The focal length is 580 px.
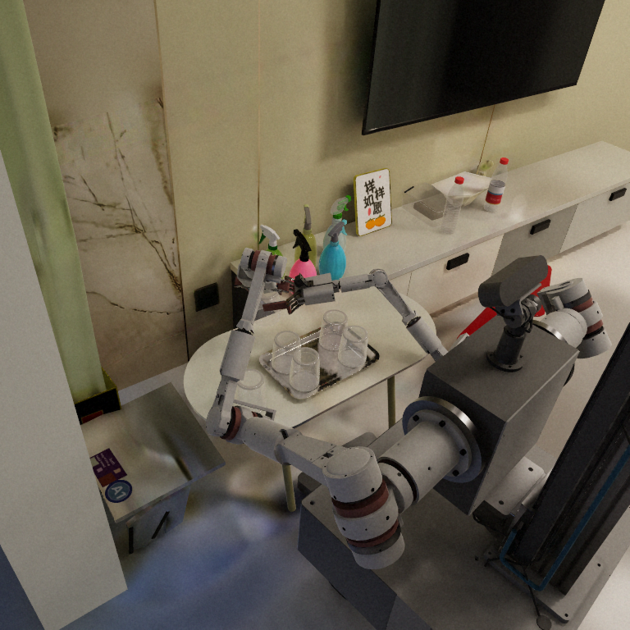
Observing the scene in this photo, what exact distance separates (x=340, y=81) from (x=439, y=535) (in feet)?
4.59

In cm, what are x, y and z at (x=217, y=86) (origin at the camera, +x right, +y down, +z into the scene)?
(-27.4, -64.4, 163.1)

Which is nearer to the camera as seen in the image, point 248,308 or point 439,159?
point 248,308

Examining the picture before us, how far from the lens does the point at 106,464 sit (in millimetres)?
1515

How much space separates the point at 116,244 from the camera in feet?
5.61

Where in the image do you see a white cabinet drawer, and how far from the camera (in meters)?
[596, 209], 2.776 meters

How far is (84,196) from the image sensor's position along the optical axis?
157.1cm

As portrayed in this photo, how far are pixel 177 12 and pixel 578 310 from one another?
3.973 feet

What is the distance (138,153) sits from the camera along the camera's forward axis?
159.7cm

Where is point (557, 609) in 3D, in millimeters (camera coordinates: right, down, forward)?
(471, 573, 1125)

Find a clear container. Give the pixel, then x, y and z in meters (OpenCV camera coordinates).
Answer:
(424, 198), at (0.437, -0.467, 2.311)

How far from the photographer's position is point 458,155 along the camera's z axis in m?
2.47

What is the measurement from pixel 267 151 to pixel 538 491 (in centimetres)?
128.2

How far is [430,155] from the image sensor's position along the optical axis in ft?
7.72

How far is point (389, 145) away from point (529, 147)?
960mm

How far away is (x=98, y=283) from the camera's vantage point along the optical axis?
1.75 m

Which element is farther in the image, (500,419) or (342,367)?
(342,367)

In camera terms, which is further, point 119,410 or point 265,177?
point 265,177

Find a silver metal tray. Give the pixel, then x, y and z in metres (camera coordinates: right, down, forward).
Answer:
[331,365], at (0.047, 0.141, 1.619)

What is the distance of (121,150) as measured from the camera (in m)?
1.56
